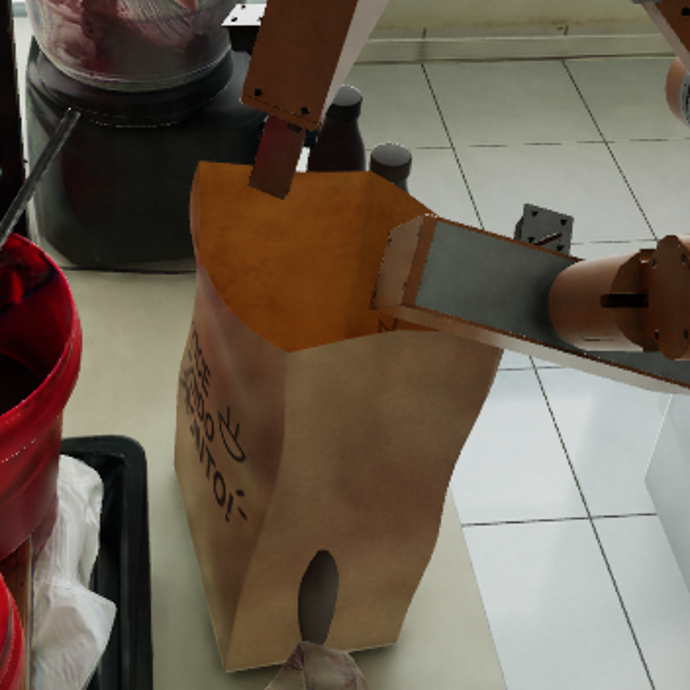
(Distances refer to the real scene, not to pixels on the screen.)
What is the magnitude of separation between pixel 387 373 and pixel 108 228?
0.46 meters

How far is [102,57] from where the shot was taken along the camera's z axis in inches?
40.60

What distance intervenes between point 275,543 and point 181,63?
0.43 metres

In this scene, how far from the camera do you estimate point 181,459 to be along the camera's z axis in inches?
37.87

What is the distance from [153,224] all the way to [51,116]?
0.415 ft

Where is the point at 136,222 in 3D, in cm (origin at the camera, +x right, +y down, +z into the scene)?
(-17.8, -10.4, 114.1)

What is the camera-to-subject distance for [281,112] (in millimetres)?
704

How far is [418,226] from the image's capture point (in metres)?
0.63

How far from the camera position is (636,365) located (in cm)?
63.5

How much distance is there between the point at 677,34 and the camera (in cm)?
71.4

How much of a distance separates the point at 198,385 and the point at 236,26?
0.23 metres

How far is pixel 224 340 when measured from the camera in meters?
0.77

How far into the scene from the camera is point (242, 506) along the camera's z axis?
0.82m

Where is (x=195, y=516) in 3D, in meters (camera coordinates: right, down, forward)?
(-0.102, 0.116, 0.924)

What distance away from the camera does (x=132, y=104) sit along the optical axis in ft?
3.51

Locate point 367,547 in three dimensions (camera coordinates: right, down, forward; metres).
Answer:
(0.013, 0.122, 0.831)
